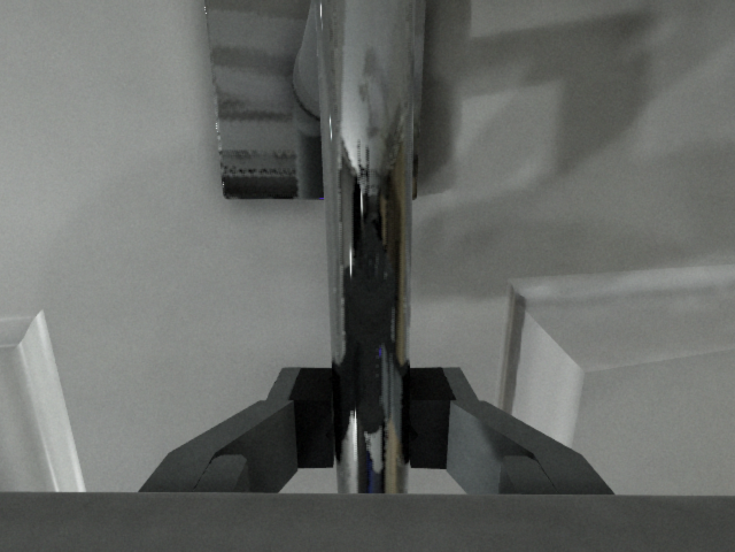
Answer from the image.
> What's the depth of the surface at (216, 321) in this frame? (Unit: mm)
Close to 117 millimetres.
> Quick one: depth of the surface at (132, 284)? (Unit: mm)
Roughly 107 millimetres.
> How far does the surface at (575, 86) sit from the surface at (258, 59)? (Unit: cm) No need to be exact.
I get 13 centimetres.
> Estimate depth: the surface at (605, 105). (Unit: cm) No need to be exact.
Depth: 14 centimetres.
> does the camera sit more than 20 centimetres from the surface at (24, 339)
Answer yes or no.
No
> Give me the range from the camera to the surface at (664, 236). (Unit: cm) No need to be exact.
It's 17 centimetres away.
